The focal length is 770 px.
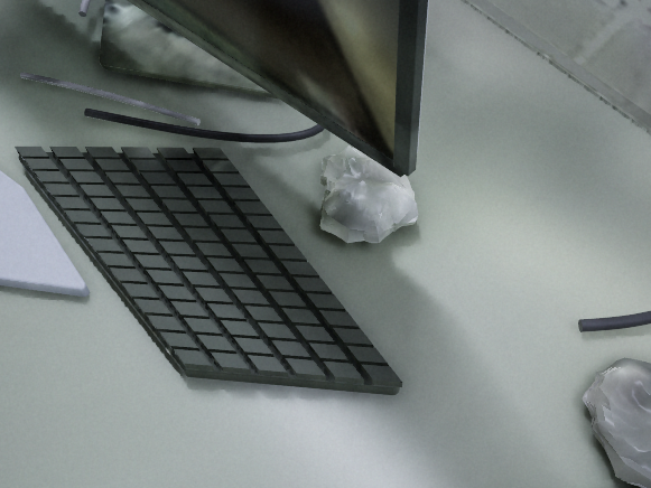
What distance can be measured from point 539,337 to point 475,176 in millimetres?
162

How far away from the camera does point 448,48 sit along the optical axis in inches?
30.32

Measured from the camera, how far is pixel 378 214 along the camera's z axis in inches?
24.56

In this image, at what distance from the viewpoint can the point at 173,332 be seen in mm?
579

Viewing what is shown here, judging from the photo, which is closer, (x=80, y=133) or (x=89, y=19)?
(x=80, y=133)

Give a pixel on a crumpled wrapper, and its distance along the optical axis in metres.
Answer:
(352, 190), 0.629 metres

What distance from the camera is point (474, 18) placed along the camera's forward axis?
0.793 m

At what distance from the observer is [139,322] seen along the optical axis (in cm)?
61.3

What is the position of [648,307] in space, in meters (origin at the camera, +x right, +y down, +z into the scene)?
(0.251, 0.049, 0.600)

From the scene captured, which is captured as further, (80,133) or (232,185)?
(80,133)

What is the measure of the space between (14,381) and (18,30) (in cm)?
40.5

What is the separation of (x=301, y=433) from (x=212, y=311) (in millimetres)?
116

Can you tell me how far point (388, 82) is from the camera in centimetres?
48.2

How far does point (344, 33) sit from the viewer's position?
481mm

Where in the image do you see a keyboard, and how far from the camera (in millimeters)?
[155,233], 630 millimeters

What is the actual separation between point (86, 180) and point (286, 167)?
17.2cm

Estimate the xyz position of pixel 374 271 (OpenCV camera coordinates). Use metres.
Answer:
(0.040, 0.022, 0.629)

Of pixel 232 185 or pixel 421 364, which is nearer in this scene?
pixel 421 364

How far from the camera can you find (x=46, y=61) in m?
0.786
